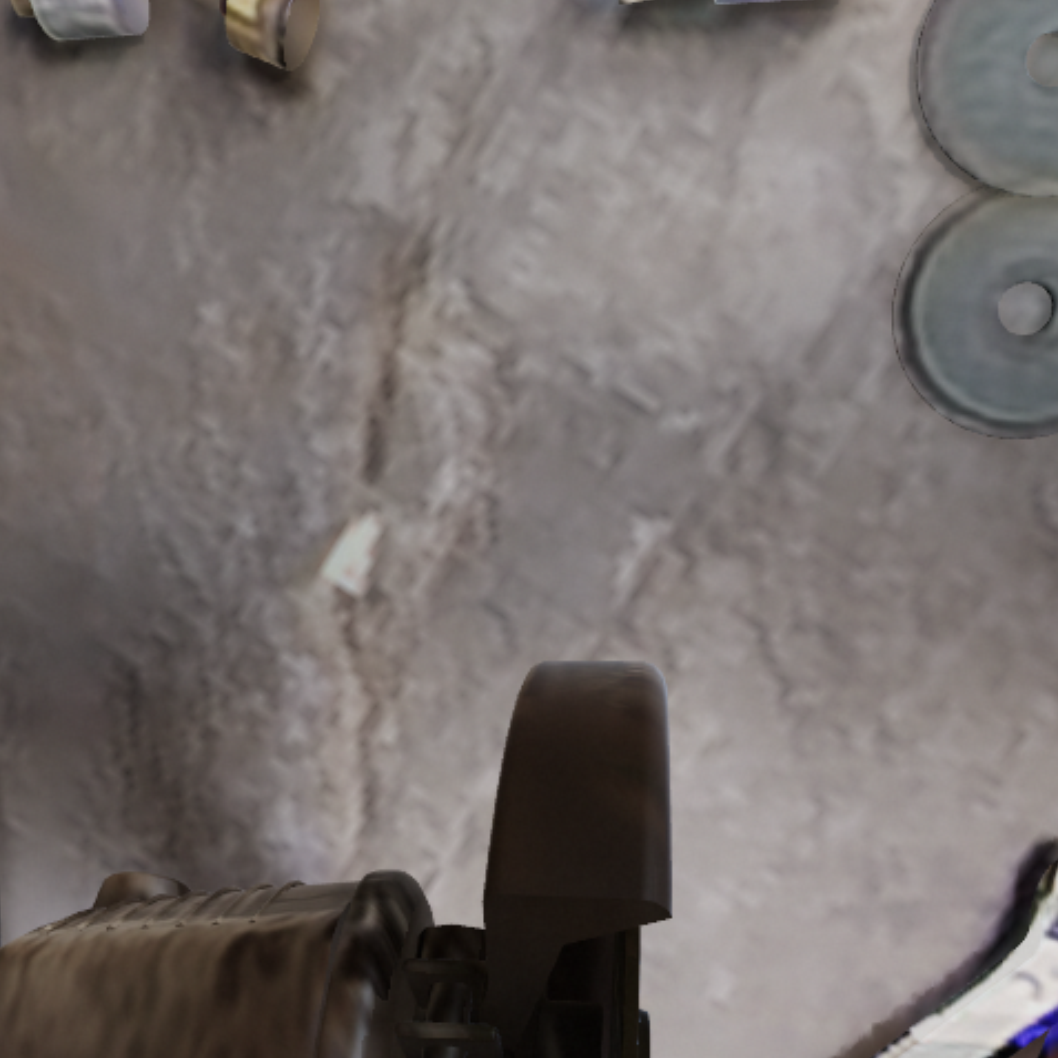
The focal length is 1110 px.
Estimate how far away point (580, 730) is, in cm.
11.9
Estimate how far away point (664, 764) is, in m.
0.116
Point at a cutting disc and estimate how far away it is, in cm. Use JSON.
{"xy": [1005, 247], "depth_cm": 34.2}
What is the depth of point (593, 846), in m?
0.105
